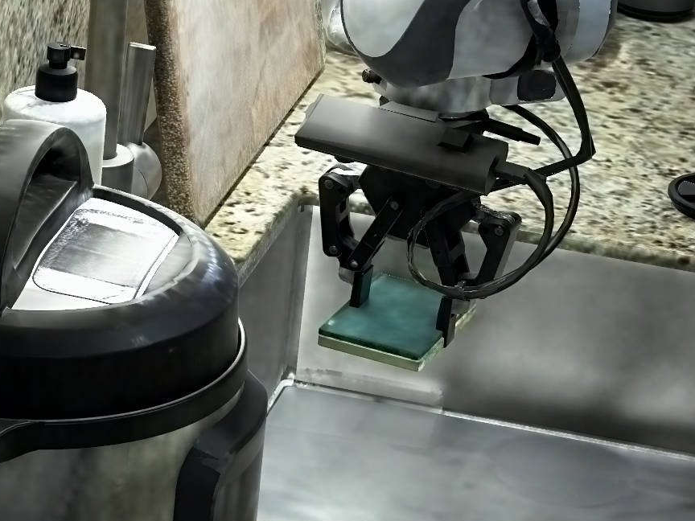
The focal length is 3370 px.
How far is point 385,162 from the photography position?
2183mm

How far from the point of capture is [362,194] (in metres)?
2.385

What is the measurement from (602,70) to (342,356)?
16.18 inches

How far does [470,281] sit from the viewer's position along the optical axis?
2.291m

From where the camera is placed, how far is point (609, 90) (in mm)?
2651

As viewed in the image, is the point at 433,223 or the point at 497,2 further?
the point at 433,223

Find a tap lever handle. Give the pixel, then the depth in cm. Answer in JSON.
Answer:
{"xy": [137, 53], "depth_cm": 217.8}

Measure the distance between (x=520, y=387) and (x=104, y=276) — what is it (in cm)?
84.0

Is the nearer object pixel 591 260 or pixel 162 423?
pixel 162 423

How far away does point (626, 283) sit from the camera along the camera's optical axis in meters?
2.353

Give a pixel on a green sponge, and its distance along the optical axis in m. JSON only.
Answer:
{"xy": [405, 311], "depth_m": 2.332}

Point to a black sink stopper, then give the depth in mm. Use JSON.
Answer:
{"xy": [691, 190], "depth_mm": 2429}

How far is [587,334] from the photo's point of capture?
2.372 metres

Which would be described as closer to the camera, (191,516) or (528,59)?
(191,516)

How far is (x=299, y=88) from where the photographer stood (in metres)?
2.547

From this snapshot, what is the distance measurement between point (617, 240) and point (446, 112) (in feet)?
0.612

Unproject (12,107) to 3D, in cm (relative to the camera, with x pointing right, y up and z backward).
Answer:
(-19.6, 9.0, -197.2)

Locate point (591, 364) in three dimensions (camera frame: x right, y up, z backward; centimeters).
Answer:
(17.2, -7.3, -237.8)

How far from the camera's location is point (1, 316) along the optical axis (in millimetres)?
1540

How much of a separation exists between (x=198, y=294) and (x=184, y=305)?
15 millimetres
